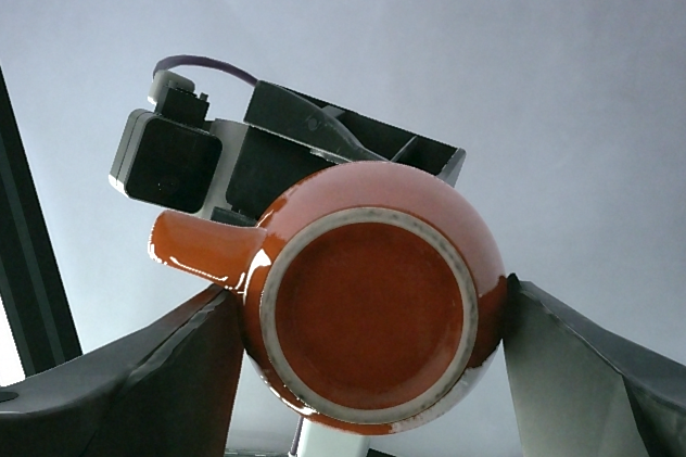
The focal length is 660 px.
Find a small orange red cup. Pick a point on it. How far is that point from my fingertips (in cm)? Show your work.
Where the fingertips would meet: pixel (373, 271), depth ≈ 14.4 cm
Small orange red cup: pixel (380, 245), depth ≈ 11.6 cm
Ahead = object depth − fingertip depth = 11.6 − 14.4 = -2.8 cm
Right of the fingertips ≈ 0.1 cm
Down from the fingertips ≈ -0.6 cm
Straight-line distance = √(ahead² + right² + down²) = √((-2.8)² + 0.1² + (-0.6)²) = 2.9 cm
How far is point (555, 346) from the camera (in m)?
0.11
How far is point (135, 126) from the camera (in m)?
0.31
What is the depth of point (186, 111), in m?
0.32
